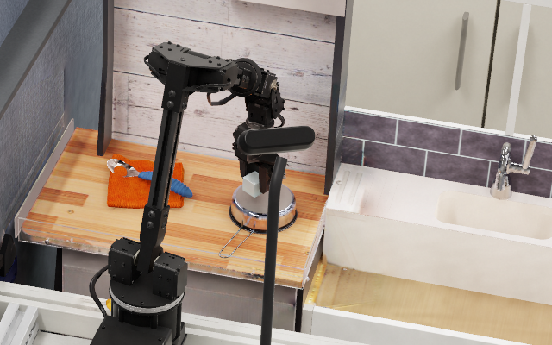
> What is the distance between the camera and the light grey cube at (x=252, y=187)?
roughly 2.85 meters
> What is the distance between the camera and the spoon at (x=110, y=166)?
roughly 2.96 meters
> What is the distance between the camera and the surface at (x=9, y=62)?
roughly 2.85 meters
